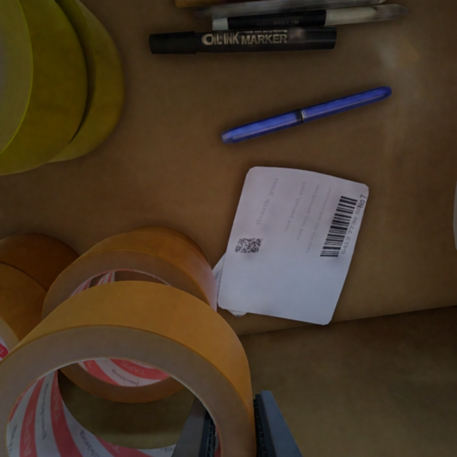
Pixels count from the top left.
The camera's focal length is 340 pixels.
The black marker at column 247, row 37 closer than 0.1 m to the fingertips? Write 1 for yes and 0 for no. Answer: 0
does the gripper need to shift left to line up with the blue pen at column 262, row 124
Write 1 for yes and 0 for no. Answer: 0
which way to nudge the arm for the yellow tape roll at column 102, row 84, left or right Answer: left
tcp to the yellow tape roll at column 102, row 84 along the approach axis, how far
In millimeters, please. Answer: 57 mm
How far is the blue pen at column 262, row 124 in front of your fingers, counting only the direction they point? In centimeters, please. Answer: 10.2 cm
